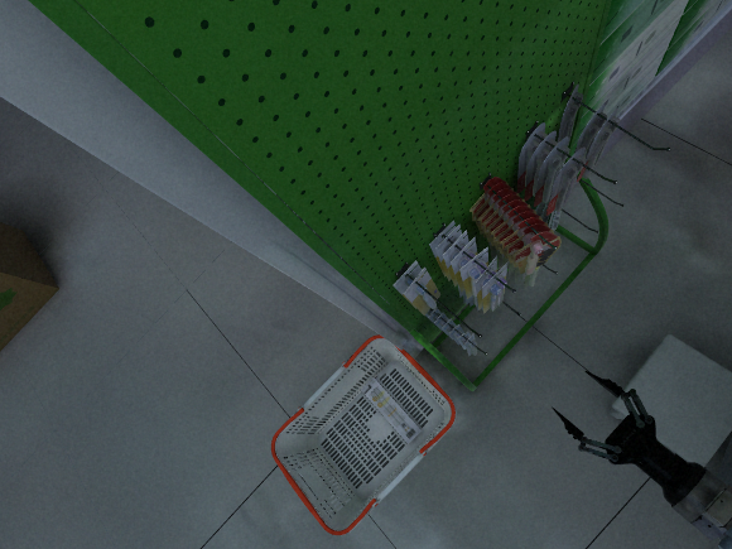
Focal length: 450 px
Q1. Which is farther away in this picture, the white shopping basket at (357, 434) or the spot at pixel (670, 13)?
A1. The white shopping basket at (357, 434)

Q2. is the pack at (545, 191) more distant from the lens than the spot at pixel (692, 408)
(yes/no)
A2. No

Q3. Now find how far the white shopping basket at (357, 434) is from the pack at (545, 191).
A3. 1.01 meters

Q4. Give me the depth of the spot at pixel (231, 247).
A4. 1.90 meters

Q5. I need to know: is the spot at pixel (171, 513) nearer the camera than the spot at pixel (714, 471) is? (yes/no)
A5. No

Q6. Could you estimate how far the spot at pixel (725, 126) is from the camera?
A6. 1.49 meters

